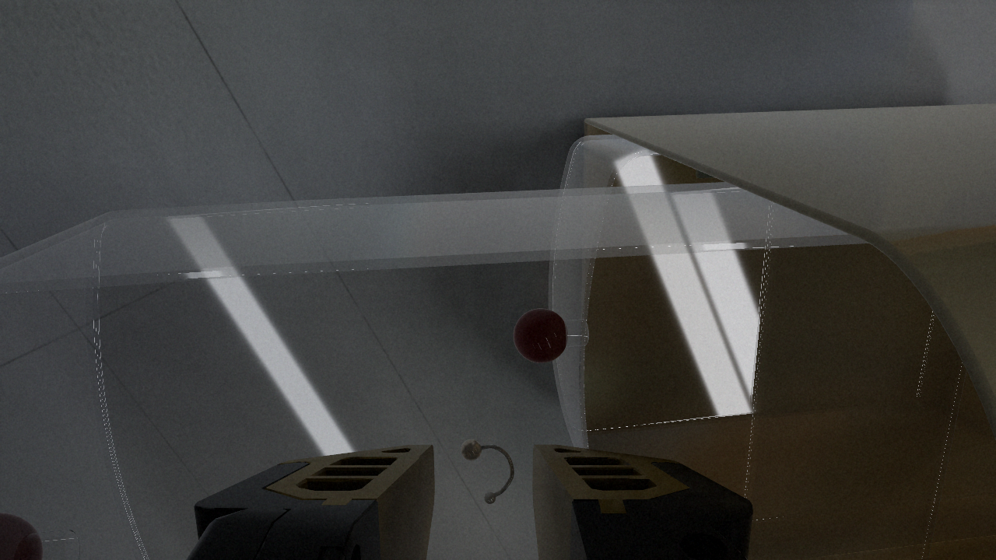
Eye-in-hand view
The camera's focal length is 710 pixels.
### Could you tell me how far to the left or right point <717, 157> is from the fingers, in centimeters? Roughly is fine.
Right 5 centimeters

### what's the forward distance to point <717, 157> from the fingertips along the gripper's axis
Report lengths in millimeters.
~8 millimeters

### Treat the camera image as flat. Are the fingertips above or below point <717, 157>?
Below

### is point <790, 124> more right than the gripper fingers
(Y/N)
Y

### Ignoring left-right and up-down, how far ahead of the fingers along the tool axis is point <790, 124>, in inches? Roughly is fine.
~3 inches

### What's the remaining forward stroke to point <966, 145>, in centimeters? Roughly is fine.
~2 centimeters

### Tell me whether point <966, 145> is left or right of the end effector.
Right

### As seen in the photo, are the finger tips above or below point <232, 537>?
Above

